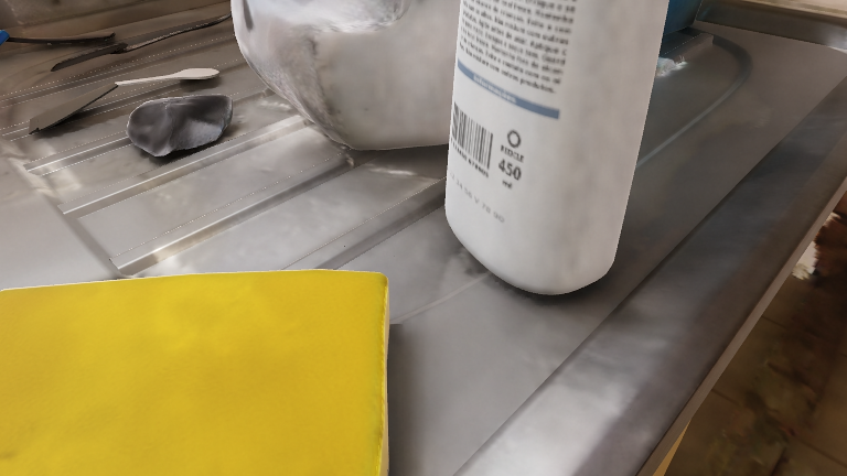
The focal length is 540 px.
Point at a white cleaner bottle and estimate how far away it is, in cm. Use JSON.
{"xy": [569, 96], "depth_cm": 13.9}
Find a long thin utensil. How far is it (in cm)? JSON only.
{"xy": [32, 41], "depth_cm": 39.2}
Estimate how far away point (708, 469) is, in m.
1.057
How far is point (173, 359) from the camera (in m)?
0.137
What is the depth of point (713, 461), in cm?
107.1
